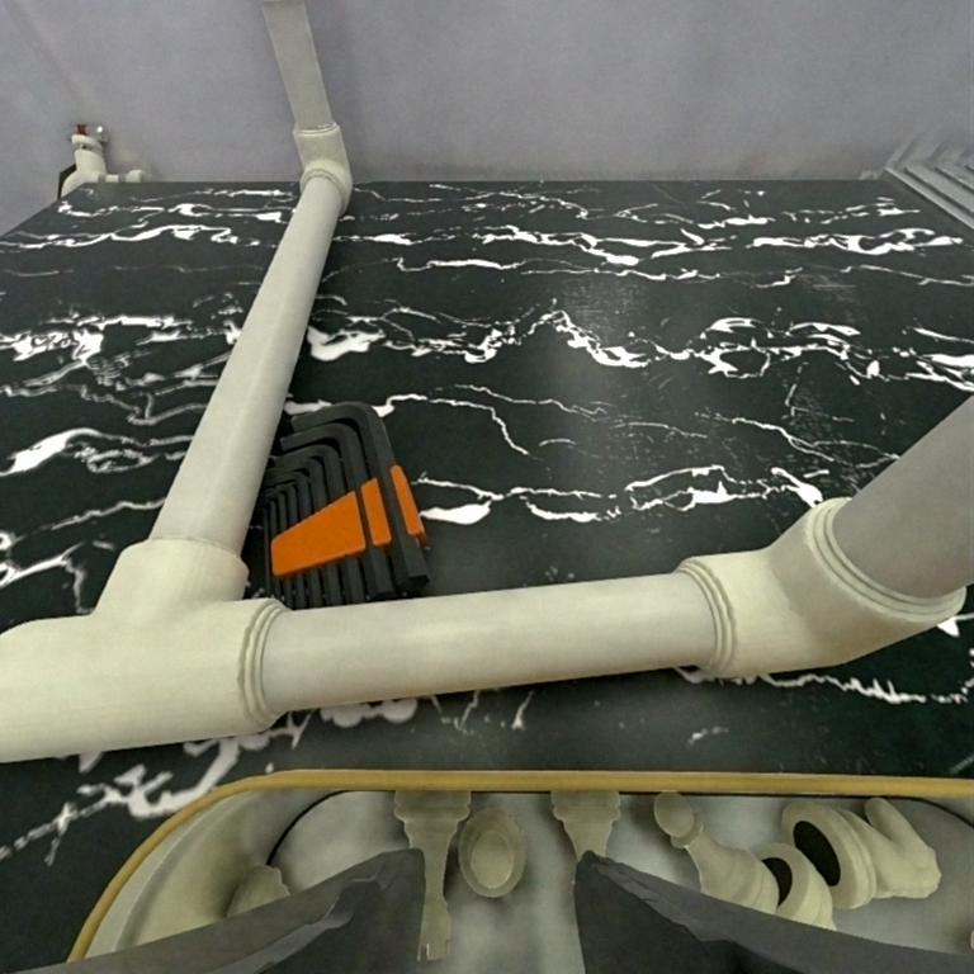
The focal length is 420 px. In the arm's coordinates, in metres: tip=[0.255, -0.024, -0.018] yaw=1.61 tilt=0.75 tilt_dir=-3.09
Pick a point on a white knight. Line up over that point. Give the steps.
White knight: pixel (869, 855)
Where the gripper would land: (493, 835)
Error right in the picture ≈ 0.081 m
Error up in the picture ≈ -0.003 m
Picture right, in the arm's axes = (cos(yaw), sin(yaw)) = (cos(1.61), sin(1.61)) = (-0.039, 0.999)
Picture up, in the arm's axes = (-sin(yaw), cos(yaw)) = (-0.999, -0.039)
Move = error right * picture right + error up * picture up = 0.081 * (-0.039, 0.999) + (-0.003) * (-0.999, -0.039) = (0.000, 0.081) m
Target = tip + move = (0.255, -0.024) + (0.000, 0.081) = (0.255, 0.057) m
Distance to move = sqrt(0.000^2 + 0.081^2) = 0.081 m
Already lined up (within 0.02 m)? 0.081 >= 0.02, so no
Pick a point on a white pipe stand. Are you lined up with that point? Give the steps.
White pipe stand: pixel (836, 589)
Where the gripper would land: (493, 835)
Error right in the picture ≈ 0.079 m
Error up in the picture ≈ 0.045 m
Picture right, in the arm's axes = (cos(yaw), sin(yaw)) = (cos(1.61), sin(1.61)) = (-0.039, 0.999)
Picture up, in the arm's axes = (-sin(yaw), cos(yaw)) = (-0.999, -0.039)
Move = error right * picture right + error up * picture up = 0.079 * (-0.039, 0.999) + 0.045 * (-0.999, -0.039) = (-0.048, 0.077) m
Target = tip + move = (0.255, -0.024) + (-0.048, 0.077) = (0.207, 0.053) m
Distance to move = sqrt((-0.048)^2 + 0.077^2) = 0.091 m
Lined up (within 0.02 m)? 0.091 >= 0.02, so no
